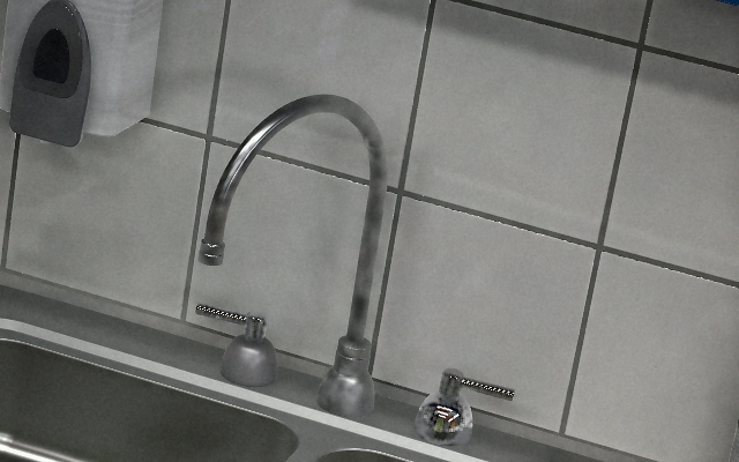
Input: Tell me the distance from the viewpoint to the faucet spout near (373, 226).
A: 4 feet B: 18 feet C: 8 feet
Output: C
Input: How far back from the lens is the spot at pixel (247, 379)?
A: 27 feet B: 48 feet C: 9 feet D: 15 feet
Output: C
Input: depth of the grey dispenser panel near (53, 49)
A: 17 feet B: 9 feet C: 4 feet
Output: B
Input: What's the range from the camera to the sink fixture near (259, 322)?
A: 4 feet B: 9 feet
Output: B
